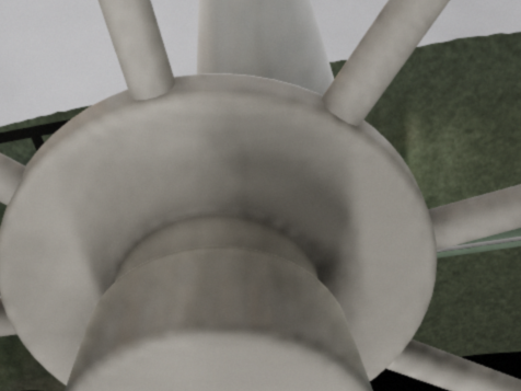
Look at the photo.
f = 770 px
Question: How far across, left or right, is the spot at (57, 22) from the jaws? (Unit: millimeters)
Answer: 108 to the left

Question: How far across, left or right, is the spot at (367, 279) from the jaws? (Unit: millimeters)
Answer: 13 to the right

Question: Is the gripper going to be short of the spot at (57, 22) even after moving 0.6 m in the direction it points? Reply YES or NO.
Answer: NO

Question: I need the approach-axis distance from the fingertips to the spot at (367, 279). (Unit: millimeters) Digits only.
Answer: 5

